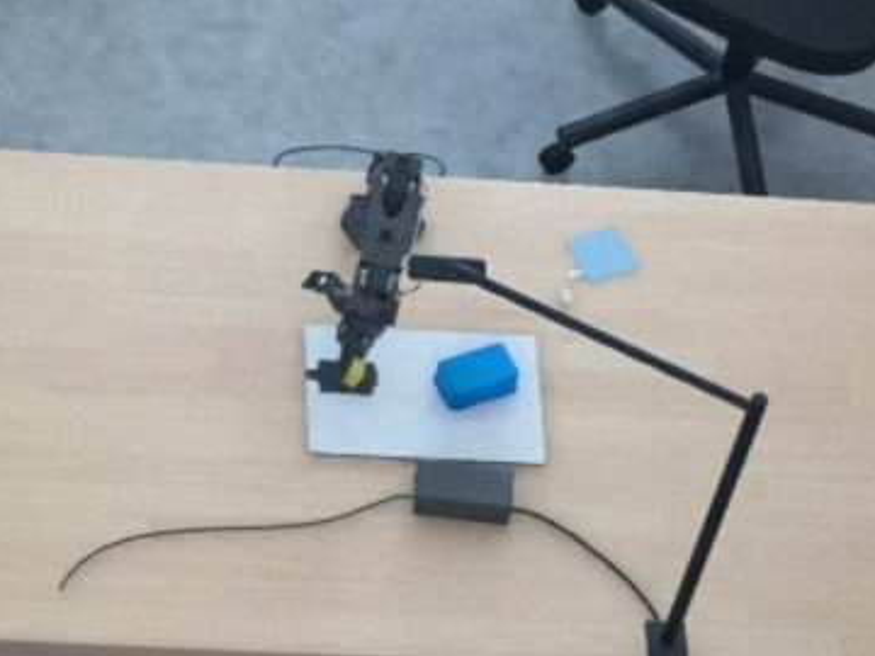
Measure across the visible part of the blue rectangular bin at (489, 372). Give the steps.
Actual span ~ 10.3 cm
Opposite edges: (437, 389), (514, 364)
Span in pixels = sqrt((514 - 437)**2 + (389 - 364)**2) = 81 px
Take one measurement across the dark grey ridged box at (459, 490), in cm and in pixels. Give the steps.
Actual span ~ 12.4 cm
Opposite edges: (413, 485), (512, 497)
Span in pixels = sqrt((512 - 413)**2 + (497 - 485)**2) = 100 px
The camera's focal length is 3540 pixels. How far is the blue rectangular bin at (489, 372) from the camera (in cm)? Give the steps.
Depth = focal length * actual span / span in pixels = 3540 * 10.3 / 81 = 450.1 cm
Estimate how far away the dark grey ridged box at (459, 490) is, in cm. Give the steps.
Depth = focal length * actual span / span in pixels = 3540 * 12.4 / 100 = 439.0 cm
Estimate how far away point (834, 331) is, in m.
4.646
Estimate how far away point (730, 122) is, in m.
5.707
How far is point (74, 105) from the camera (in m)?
5.686
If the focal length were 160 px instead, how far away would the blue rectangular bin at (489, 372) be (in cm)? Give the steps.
Depth = focal length * actual span / span in pixels = 160 * 10.3 / 81 = 20.3 cm
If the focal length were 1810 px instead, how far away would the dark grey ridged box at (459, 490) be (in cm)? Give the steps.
Depth = focal length * actual span / span in pixels = 1810 * 12.4 / 100 = 224.4 cm
